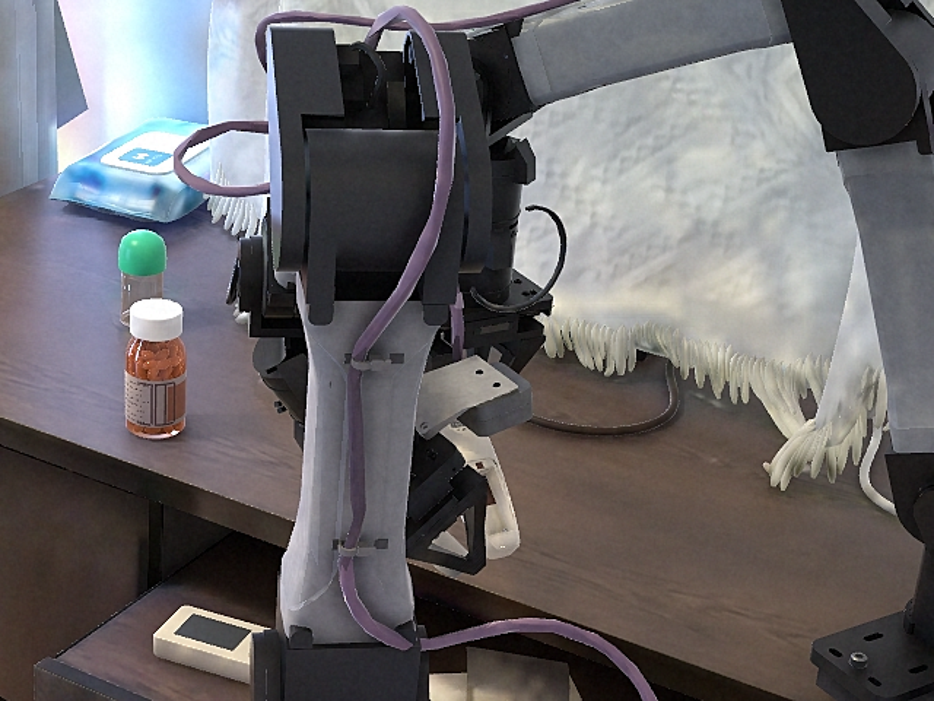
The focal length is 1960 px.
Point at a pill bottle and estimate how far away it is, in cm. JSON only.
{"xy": [148, 397], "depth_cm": 150.3}
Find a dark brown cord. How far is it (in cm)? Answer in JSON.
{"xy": [581, 430], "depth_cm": 157.8}
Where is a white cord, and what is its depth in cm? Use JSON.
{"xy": [867, 460], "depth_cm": 156.3}
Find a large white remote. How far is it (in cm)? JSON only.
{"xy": [188, 631], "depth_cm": 146.4}
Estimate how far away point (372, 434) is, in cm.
89.4
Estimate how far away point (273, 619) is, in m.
1.526
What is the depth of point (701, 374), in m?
1.639
